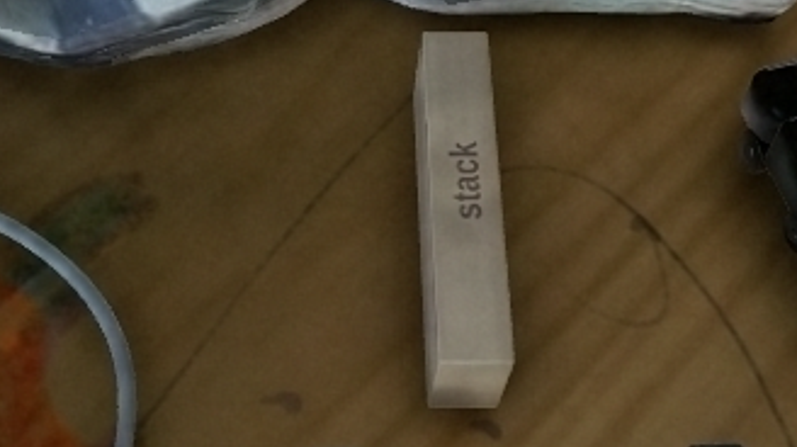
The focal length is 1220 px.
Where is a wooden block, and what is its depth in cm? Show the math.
Position in the image: (470, 149)
Opposite edges: (454, 31), (472, 407)
Size in the image = √((472 − 454)² + (407 − 31)²) = 376 px
Real size ≈ 7.9 cm
Depth = focal length × real size / size in the image = 1220 × 7.9 / 376 = 25.6 cm
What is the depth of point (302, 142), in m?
0.275
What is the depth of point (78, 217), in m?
0.265
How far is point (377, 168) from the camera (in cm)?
27.1
